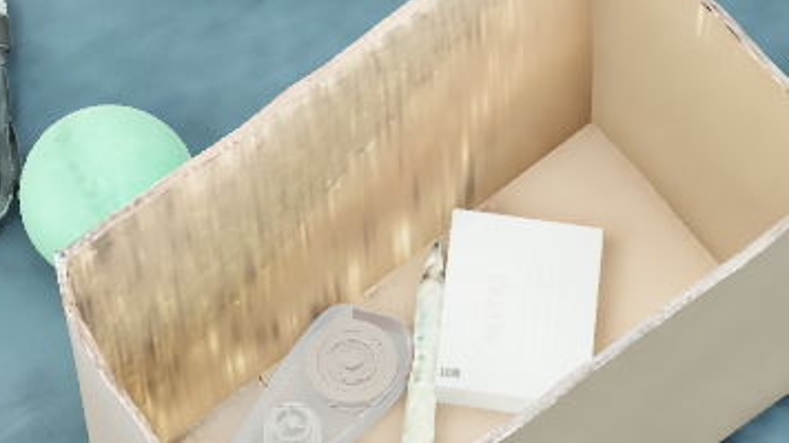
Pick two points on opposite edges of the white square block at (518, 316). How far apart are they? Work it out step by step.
True span ≈ 7.1 cm
Endpoints: (508, 411), (529, 219)
Apparent span = √((529 - 508)² + (411 - 219)²) = 193 px
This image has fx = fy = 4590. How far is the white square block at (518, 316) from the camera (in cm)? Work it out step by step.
Depth = focal length × true span / apparent span = 4590 × 7.1 / 193 = 168.9 cm
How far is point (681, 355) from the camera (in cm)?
148.4
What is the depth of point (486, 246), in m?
1.608
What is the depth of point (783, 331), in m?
1.541
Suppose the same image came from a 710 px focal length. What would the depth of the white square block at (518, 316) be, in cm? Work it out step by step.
Depth = focal length × true span / apparent span = 710 × 7.1 / 193 = 26.1 cm
